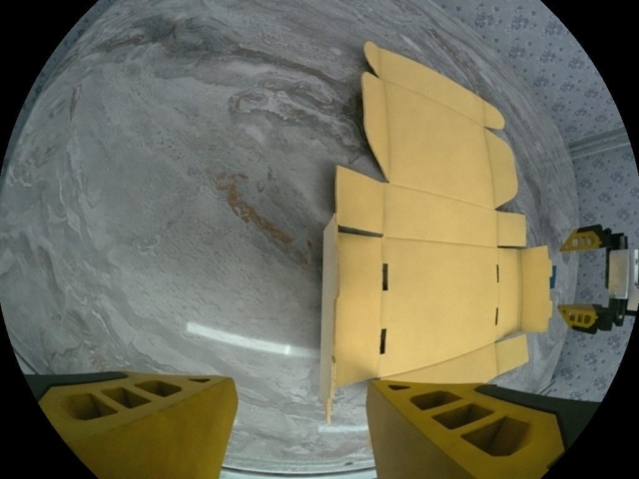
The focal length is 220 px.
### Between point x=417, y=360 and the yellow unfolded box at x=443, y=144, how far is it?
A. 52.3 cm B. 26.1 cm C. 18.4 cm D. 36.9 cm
C

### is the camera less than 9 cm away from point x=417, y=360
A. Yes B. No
B

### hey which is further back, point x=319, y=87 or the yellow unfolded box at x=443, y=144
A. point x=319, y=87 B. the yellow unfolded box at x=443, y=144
B

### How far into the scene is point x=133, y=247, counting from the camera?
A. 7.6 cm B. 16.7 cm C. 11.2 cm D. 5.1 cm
C

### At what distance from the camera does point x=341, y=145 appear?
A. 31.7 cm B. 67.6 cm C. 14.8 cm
C

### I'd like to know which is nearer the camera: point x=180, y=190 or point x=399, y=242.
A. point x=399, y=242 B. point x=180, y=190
B

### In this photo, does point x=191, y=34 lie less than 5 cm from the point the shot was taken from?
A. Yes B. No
B

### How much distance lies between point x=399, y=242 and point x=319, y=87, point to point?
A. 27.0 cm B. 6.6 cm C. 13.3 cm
C

